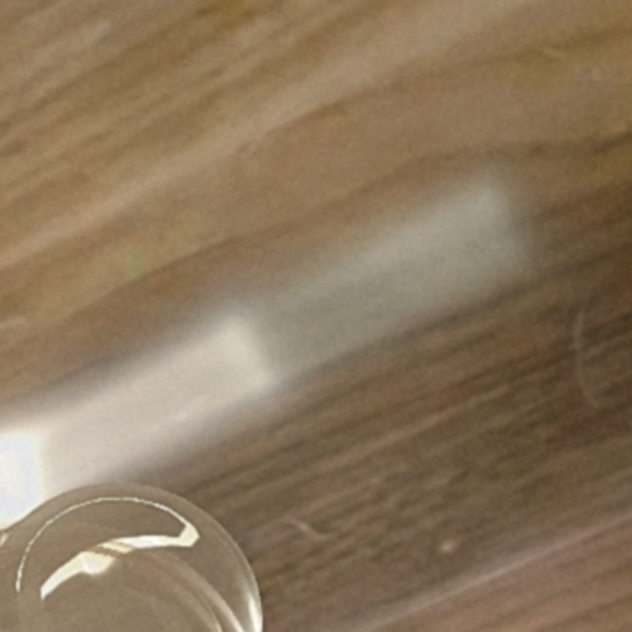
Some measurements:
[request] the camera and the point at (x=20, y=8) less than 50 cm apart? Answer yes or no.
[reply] Yes
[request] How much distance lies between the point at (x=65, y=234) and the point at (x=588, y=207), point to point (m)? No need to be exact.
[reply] 0.11 m
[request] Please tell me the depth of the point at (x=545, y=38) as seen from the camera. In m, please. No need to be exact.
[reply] 0.24 m
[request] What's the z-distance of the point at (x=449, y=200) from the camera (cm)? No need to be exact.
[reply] 24 cm
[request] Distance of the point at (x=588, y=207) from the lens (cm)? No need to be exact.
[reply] 24 cm
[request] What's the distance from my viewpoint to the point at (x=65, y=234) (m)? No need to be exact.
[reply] 0.25 m
